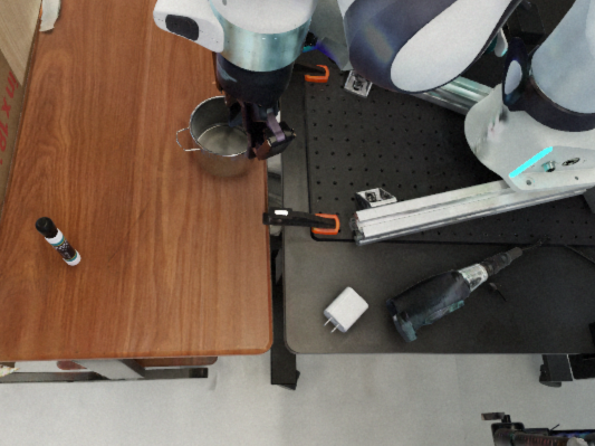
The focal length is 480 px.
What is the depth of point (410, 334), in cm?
61.7
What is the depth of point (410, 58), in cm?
30.5
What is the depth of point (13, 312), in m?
0.58
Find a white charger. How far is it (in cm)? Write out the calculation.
Position in the image: (346, 301)
Edges: (332, 323), (359, 295)
Apparent size = √((359 − 332)² + (323 − 295)²) = 39 px
Actual size ≈ 5.2 cm
Depth = focal length × actual size ÷ apparent size = 480 × 5.2 ÷ 39 = 64.0 cm
